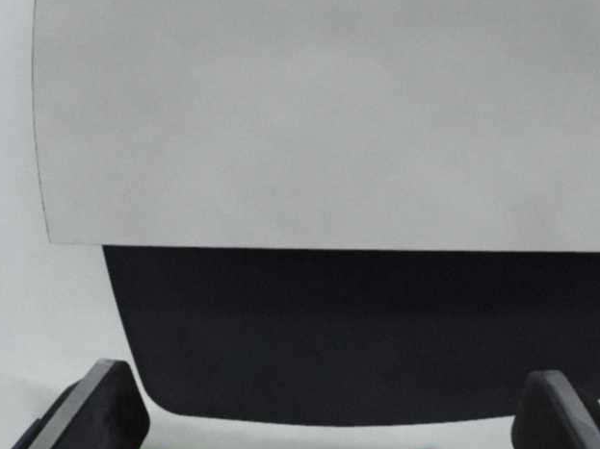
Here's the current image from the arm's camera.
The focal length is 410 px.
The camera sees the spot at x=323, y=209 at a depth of ninety-two millimetres.
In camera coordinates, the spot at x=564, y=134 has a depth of seventy-eight millimetres.
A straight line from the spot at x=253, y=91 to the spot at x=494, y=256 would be one hundred thirty millimetres long.
